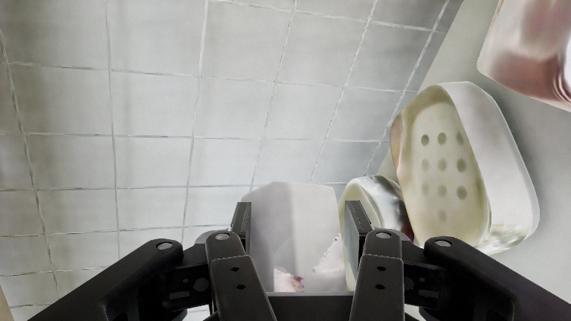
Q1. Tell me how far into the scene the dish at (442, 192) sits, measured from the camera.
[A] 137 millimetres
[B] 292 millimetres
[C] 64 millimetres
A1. B

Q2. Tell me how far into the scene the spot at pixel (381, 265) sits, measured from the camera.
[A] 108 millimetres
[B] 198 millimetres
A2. A

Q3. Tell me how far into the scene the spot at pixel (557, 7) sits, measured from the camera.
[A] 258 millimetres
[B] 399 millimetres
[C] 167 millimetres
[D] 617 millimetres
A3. C

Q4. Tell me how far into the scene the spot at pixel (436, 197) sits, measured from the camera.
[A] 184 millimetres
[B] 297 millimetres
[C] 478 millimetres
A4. B

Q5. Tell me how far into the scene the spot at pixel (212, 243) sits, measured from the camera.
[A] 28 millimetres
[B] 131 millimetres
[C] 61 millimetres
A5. B

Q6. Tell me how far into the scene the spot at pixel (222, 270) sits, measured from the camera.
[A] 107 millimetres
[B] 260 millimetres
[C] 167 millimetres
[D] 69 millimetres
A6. A

